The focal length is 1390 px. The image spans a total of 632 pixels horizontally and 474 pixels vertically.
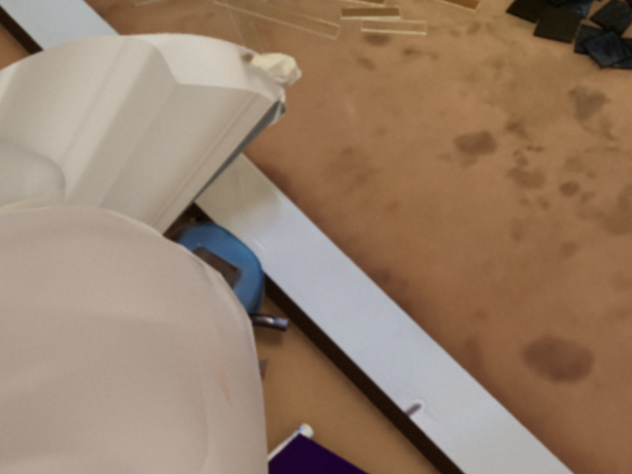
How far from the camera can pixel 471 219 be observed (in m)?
0.91

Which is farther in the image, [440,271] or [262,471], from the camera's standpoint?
[440,271]

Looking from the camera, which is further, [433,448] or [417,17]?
[417,17]

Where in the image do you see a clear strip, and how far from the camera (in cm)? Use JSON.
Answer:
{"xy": [274, 15], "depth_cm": 101.4}

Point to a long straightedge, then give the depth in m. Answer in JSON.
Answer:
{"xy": [367, 345], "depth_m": 0.823}

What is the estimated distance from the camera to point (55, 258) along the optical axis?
68.5 centimetres

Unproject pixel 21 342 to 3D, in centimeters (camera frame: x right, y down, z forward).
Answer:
(-13.9, 5.0, 65.2)

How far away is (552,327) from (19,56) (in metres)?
0.42

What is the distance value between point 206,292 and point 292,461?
0.12 m

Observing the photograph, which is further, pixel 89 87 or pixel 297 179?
pixel 297 179

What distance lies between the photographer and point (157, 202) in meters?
0.82

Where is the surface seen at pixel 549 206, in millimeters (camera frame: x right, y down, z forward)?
(155, -20, 923)

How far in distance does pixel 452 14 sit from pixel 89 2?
26.8 centimetres

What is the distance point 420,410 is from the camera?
31.43 inches

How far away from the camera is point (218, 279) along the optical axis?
0.74 m

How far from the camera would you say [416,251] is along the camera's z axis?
897 mm

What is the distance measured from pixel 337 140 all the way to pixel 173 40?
0.18 meters

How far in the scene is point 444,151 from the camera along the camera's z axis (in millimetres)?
947

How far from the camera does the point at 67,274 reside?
2.228 ft
